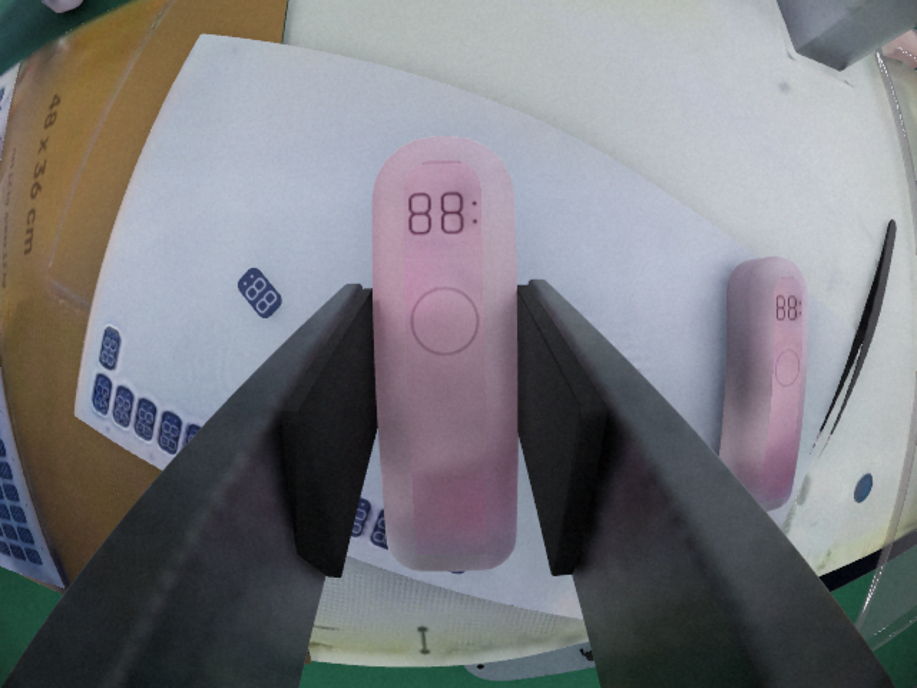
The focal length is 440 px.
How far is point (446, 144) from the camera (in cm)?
8.2
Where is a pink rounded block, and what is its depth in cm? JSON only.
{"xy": [433, 488], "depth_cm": 8.6}
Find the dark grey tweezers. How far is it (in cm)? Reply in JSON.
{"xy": [870, 310], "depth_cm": 14.6}
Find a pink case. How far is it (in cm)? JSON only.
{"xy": [752, 295], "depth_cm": 12.5}
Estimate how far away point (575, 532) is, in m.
0.05
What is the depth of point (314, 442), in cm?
4.9
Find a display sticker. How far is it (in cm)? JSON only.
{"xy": [251, 288], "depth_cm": 14.0}
